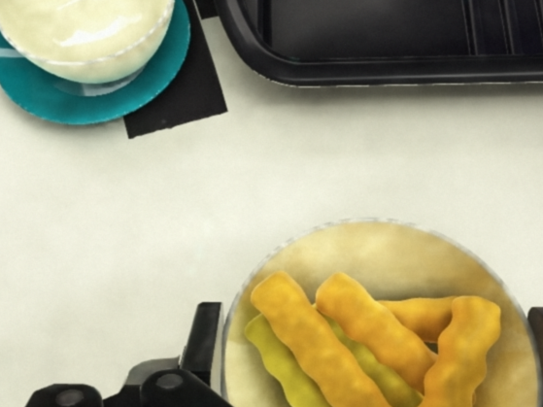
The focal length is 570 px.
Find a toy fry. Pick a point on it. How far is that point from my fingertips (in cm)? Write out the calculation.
Where the fingertips would meet: pixel (365, 317), depth ≈ 16.7 cm
Toy fry: pixel (273, 304), depth ≈ 14.9 cm
Forward = object depth - fingertip depth = 14.9 - 16.7 = -1.8 cm
Right of the fingertips ≈ -2.8 cm
Down from the fingertips ≈ -0.5 cm
Straight-line distance = √(forward² + right² + down²) = √((-1.8)² + (-2.8)² + (-0.5)²) = 3.4 cm
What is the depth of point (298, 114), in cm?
27.4
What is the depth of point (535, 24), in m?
0.28
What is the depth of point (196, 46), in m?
0.29
